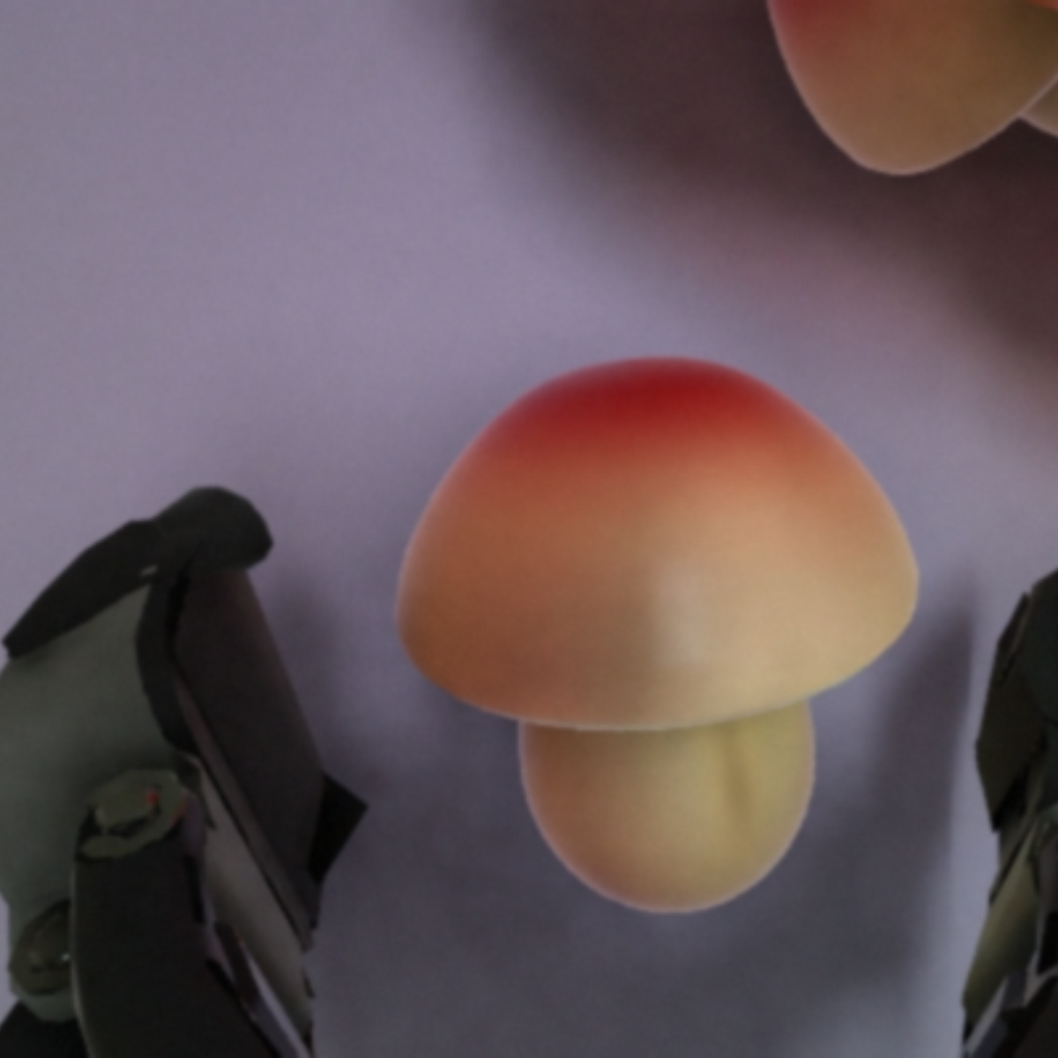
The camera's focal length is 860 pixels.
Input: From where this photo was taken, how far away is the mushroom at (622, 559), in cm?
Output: 8.6 cm from the camera.
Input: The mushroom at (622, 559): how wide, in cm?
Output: 4.9 cm, roughly.
